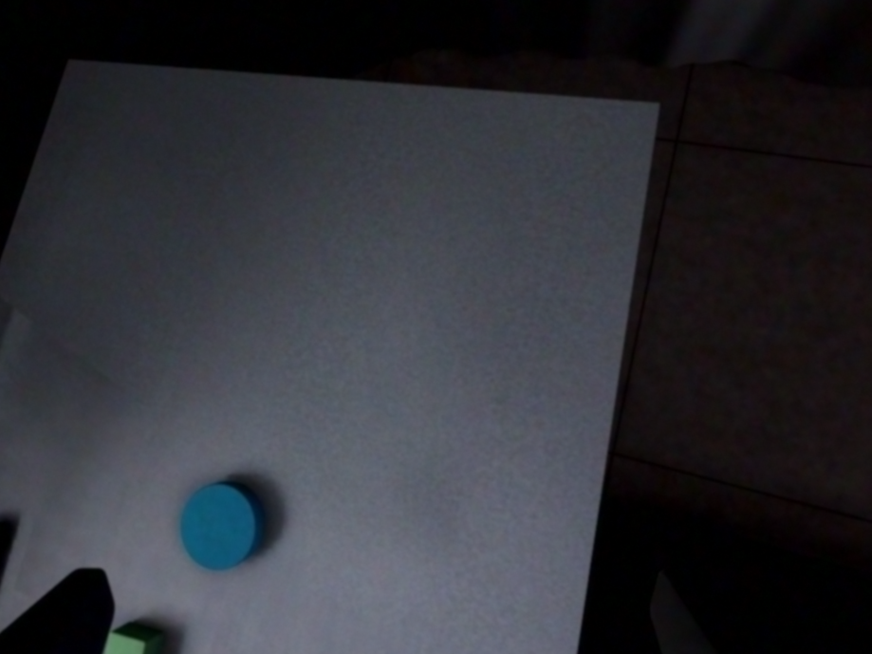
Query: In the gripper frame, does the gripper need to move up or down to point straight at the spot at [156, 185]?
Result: Down.
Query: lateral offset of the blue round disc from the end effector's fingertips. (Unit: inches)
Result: Left 4.2 inches.
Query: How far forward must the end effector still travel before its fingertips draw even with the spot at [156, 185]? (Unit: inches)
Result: 14.8 inches.
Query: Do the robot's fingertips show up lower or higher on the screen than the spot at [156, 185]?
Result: Lower.
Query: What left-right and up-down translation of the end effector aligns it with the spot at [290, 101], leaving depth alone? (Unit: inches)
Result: Left 2.8 inches; up 1.4 inches.
